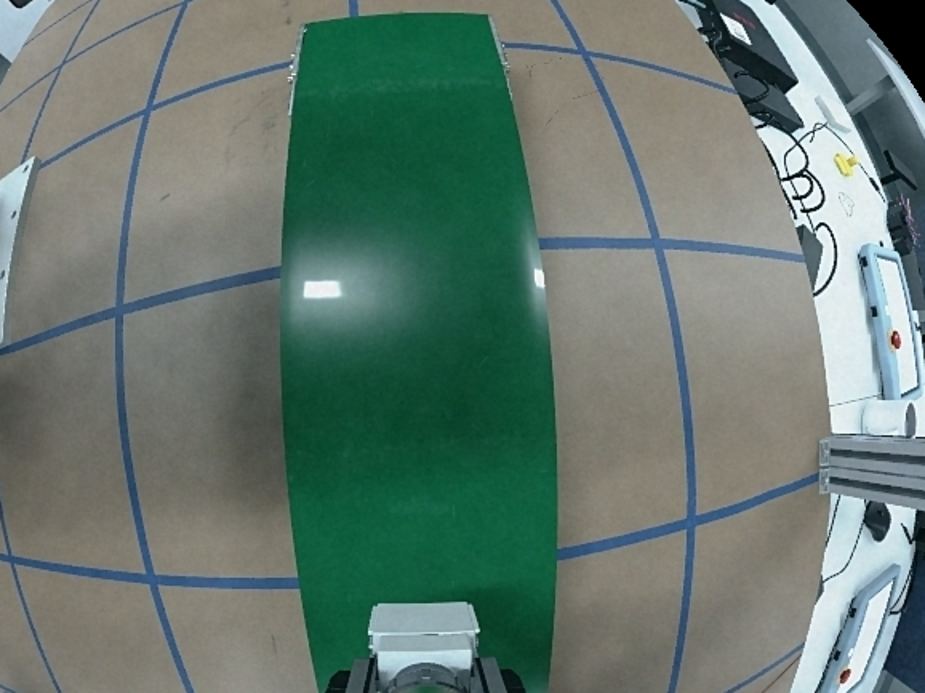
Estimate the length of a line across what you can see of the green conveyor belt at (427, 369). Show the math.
Actual size ≈ 15.0 cm
Edges: (281, 375), (551, 364)
Apparent size = √((551 - 281)² + (375 - 364)²) = 270 px
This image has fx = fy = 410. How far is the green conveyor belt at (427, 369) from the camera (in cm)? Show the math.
Depth = focal length × actual size / apparent size = 410 × 15.0 / 270 = 22.8 cm
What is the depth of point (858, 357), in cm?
37.5
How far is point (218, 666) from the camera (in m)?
0.284
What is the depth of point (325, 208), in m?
0.221
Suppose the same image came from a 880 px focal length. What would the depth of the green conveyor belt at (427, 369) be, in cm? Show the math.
Depth = focal length × actual size / apparent size = 880 × 15.0 / 270 = 48.9 cm
